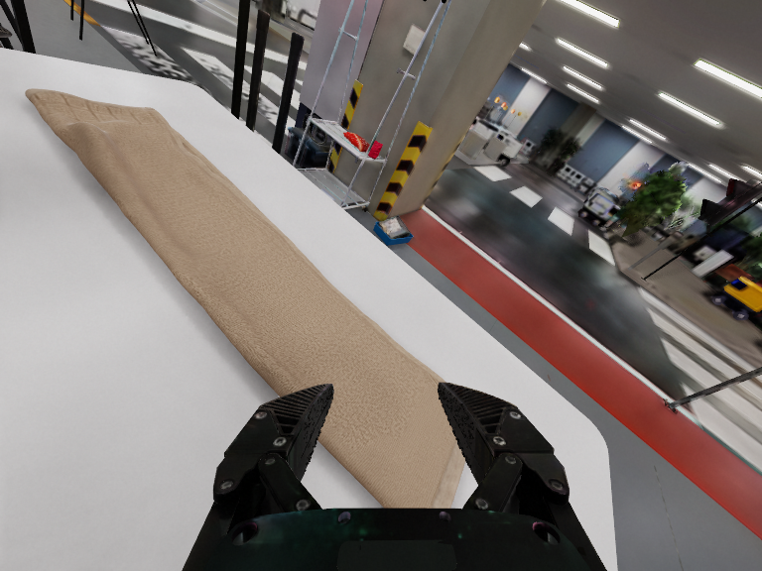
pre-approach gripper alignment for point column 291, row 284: Left by 12.6 centimeters / up by 5.2 centimeters.
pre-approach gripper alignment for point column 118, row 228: Left by 32.4 centimeters / up by 12.3 centimeters.
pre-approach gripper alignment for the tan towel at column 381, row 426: Left by 0.3 centimeters / down by 9.2 centimeters.
